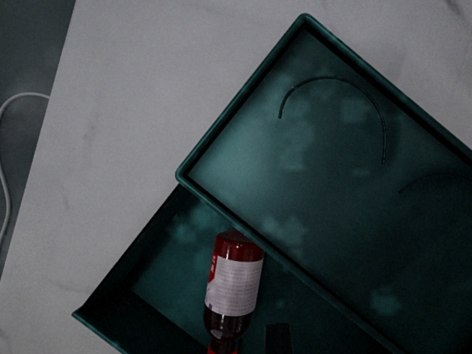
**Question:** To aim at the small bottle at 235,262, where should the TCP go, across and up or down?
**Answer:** Approximately 30 mm left and 13 mm up.

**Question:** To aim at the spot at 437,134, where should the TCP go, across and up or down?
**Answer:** Approximately 110 mm right and 107 mm up.

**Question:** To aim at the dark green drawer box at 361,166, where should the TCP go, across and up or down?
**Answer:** Approximately 60 mm right and 86 mm up.

